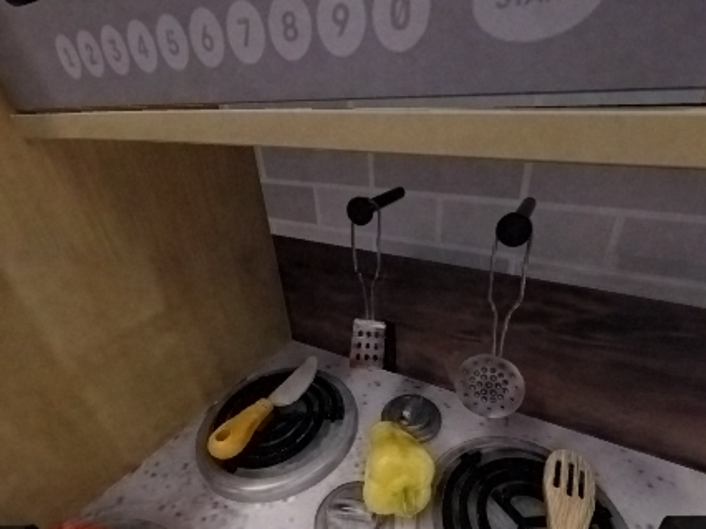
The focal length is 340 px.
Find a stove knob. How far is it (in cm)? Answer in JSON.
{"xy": [350, 523], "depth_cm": 21.6}
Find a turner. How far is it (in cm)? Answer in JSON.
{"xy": [362, 360], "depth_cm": 27.3}
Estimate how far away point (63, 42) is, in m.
0.130
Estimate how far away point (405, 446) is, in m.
0.222
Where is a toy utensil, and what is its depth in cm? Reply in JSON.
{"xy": [239, 425], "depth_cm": 25.4}
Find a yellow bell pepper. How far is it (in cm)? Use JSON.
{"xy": [398, 451], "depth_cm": 21.3}
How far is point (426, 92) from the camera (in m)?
0.081
